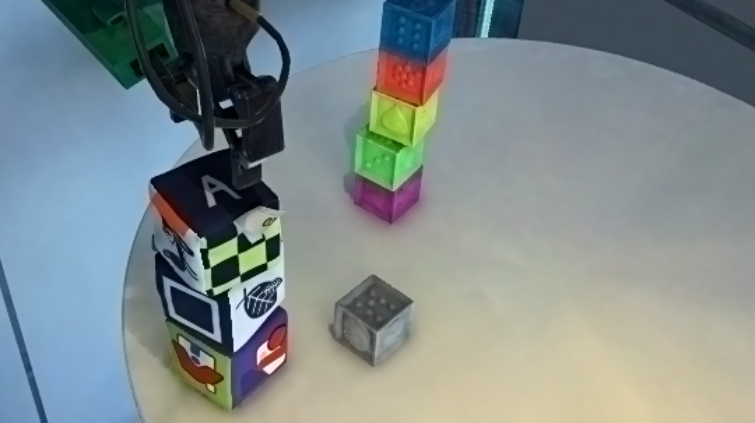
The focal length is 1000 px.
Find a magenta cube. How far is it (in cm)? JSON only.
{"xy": [390, 211], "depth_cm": 110.9}
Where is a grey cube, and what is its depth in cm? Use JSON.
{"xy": [372, 317], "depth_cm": 95.5}
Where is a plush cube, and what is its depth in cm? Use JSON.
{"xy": [236, 226], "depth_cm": 76.4}
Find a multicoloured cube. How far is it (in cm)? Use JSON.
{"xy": [236, 379], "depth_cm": 88.7}
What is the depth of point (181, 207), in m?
0.762
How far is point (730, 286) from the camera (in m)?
1.116
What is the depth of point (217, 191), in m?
0.775
